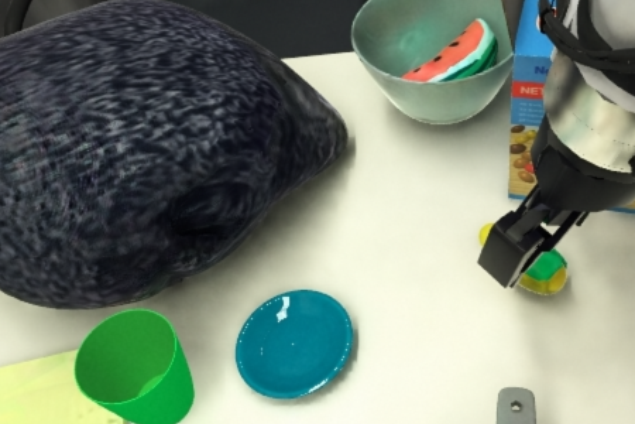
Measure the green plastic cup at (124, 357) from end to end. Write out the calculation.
True size ~ 9.3 cm
Edge pixels: (87, 336), (194, 396)
Size in pixels = sqrt((194 - 87)**2 + (396 - 336)**2) = 123 px
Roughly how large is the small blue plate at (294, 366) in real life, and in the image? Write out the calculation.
True size ~ 9.8 cm
Edge pixels: (251, 387), (337, 301)
Size in pixels = sqrt((337 - 251)**2 + (387 - 301)**2) = 122 px
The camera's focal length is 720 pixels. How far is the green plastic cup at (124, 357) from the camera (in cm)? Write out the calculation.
Distance = focal length * true size / size in pixels = 720 * 9.3 / 123 = 54.4 cm
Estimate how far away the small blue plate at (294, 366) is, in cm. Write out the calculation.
Distance = focal length * true size / size in pixels = 720 * 9.8 / 122 = 57.8 cm
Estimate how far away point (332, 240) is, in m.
0.650
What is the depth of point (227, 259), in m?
0.658
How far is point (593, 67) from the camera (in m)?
0.328
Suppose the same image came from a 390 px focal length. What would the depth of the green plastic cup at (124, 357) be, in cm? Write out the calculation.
Distance = focal length * true size / size in pixels = 390 * 9.3 / 123 = 29.5 cm
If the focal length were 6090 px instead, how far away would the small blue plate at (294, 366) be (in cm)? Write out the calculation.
Distance = focal length * true size / size in pixels = 6090 * 9.8 / 122 = 489.2 cm
